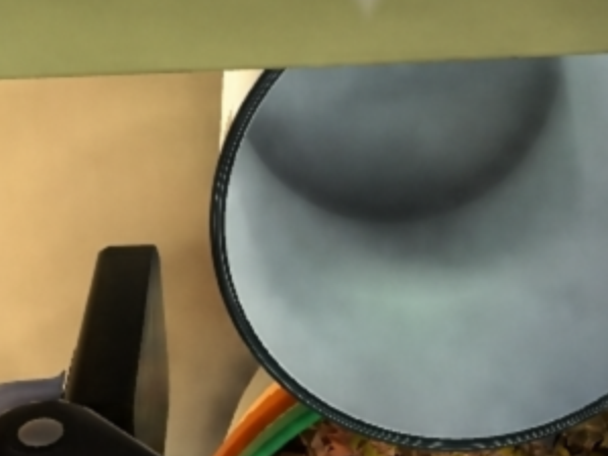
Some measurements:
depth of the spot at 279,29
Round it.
11 centimetres

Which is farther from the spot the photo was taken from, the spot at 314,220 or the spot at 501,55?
The spot at 314,220

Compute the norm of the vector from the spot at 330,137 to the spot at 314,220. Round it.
2 centimetres

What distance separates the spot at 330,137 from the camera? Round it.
27 centimetres

